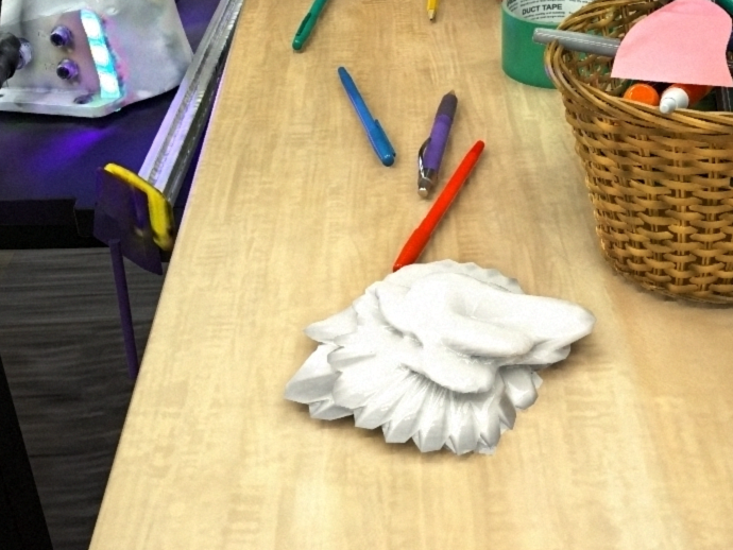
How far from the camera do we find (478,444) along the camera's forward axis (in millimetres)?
491

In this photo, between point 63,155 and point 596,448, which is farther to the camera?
point 63,155

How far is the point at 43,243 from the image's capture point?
0.891m

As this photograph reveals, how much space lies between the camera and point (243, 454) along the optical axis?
496 mm

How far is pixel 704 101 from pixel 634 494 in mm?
204

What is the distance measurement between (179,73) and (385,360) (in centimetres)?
55.4

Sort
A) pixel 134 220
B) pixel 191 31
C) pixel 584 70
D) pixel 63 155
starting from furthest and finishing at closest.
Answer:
1. pixel 191 31
2. pixel 63 155
3. pixel 134 220
4. pixel 584 70

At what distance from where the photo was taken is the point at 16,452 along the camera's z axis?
4.373 ft

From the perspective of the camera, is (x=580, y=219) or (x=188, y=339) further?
(x=580, y=219)

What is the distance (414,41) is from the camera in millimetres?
871

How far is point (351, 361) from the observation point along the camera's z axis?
1.719 feet

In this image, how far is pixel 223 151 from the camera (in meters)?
0.736

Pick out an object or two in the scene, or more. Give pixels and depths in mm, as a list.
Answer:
- grey pen [572, 40]: 549 mm

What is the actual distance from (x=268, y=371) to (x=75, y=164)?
17.11 inches

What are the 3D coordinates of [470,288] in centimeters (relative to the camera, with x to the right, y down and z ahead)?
(5.1, 0.6, 54.8)

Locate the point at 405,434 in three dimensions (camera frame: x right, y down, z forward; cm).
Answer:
(1.7, 6.9, 48.7)

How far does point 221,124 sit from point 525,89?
214 millimetres

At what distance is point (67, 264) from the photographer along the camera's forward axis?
2.431 m
